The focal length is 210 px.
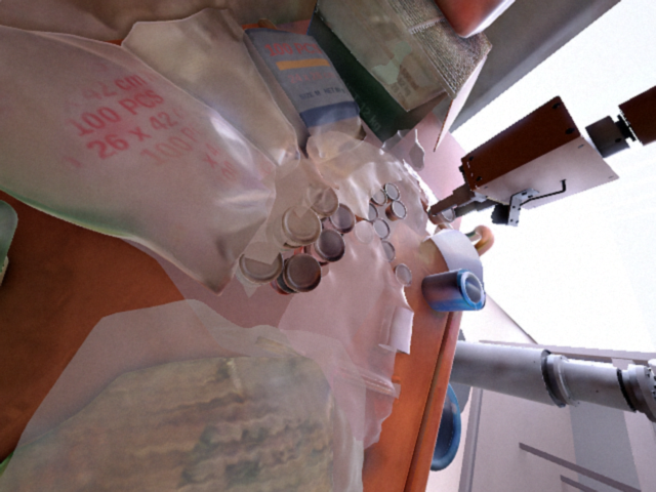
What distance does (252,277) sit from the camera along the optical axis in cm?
18.7

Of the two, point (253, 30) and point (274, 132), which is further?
point (253, 30)

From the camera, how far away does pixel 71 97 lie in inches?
5.83

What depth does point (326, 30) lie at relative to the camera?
1.271ft

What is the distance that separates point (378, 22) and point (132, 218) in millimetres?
452

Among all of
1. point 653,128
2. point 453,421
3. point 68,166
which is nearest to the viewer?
point 68,166

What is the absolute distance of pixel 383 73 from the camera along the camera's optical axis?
1.240ft

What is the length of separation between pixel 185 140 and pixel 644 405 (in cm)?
103.4

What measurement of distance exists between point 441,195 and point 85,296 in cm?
68.1

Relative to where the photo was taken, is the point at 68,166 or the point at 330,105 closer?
the point at 68,166

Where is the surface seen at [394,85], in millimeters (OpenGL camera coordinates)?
(122, 297, -381)

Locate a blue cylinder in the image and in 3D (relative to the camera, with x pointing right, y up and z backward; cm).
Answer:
(447, 292), at (20.3, -7.9, -35.0)

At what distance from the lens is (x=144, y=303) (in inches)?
7.99

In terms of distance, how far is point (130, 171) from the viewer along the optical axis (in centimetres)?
15.3

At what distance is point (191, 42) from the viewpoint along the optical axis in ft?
0.947

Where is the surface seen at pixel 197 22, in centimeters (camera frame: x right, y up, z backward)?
(-19.2, 33.0, -30.3)

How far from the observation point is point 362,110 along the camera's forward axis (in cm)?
44.3

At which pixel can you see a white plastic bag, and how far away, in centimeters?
(157, 139), 16.5 centimeters

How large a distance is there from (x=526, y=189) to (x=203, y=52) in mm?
452
